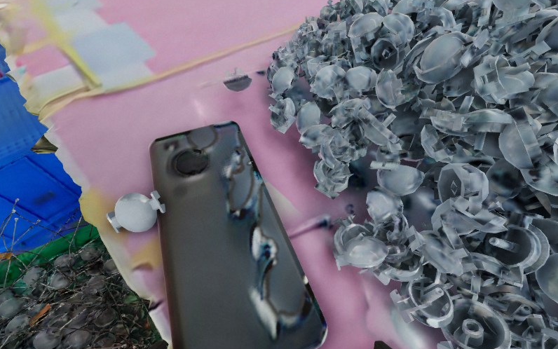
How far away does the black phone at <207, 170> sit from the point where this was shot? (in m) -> About 0.158 m
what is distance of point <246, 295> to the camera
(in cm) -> About 11.0 cm
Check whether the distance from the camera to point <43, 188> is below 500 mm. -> Nope
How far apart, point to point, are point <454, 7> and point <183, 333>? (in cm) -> About 27.0 cm
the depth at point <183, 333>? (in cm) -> About 10.0 cm
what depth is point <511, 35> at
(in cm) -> About 14.7 cm
